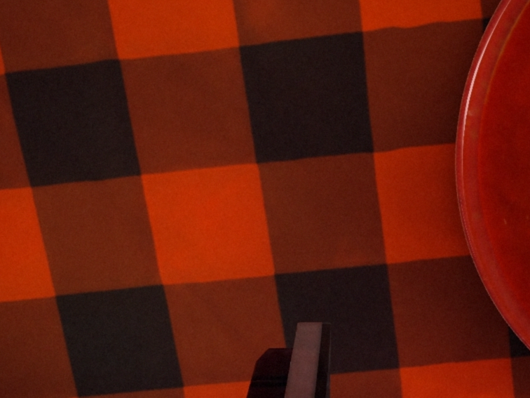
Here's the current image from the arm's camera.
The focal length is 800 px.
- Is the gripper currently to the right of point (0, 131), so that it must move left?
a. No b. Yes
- b
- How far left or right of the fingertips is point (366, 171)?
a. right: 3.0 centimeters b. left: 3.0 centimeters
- b
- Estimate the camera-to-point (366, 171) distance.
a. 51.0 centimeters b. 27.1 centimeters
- b
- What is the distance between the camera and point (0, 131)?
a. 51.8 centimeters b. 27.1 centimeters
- b
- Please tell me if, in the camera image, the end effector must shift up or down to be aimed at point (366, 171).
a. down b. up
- b
